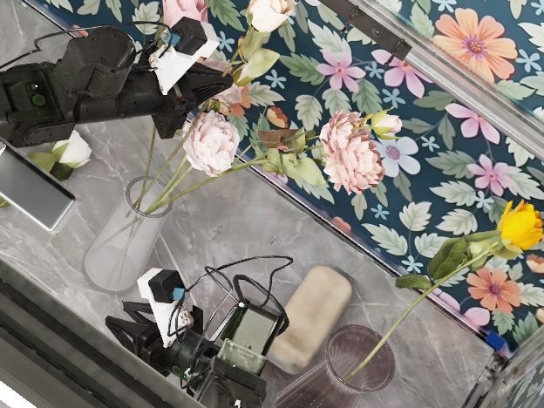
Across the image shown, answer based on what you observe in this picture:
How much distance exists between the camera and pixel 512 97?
2050 mm

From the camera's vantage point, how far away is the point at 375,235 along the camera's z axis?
2.356m

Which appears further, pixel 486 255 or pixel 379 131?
pixel 486 255

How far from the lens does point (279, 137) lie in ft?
6.039

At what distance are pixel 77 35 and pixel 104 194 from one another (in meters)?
0.308

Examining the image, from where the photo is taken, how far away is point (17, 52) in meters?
2.309

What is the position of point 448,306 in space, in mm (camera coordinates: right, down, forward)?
(275, 159, 2371)

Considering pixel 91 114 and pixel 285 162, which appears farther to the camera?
pixel 285 162

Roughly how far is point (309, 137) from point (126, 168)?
507mm

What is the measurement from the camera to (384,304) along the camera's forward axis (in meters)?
2.302

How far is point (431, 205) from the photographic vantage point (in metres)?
2.260

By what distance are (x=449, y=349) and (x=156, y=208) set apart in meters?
0.543

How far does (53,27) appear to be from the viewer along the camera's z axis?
7.760 feet

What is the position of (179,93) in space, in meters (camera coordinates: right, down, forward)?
(-0.107, -0.127, 1.750)

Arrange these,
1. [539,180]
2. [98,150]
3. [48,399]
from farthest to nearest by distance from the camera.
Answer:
[98,150] → [539,180] → [48,399]

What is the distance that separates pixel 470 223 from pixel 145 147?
50.0 centimetres

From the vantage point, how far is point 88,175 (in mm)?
2234
